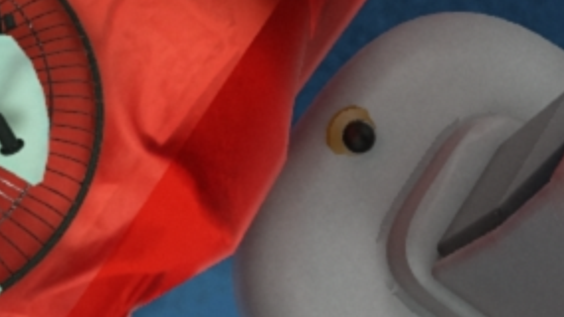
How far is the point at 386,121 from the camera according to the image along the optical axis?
1.291m

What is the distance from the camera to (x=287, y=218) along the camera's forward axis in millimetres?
1263

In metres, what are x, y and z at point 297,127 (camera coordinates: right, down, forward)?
(0.020, -0.038, 1.340)

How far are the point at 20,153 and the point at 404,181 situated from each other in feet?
2.350

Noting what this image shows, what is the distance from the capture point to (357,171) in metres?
1.276

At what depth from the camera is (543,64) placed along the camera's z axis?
52.94 inches

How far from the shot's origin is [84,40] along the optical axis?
2.361 feet

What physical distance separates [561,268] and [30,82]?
0.473m

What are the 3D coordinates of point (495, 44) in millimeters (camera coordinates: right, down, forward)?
(270, -144, 1338)

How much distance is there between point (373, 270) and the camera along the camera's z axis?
1.259 metres

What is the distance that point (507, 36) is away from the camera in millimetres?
1348

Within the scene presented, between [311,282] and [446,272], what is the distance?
18.3 cm

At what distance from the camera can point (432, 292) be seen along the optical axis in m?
1.195

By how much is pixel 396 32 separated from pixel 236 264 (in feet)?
1.152

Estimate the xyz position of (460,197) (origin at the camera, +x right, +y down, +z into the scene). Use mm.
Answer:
(202, 44, 1213)

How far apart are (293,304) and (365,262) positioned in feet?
0.310

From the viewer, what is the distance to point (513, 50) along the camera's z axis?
1.340 m
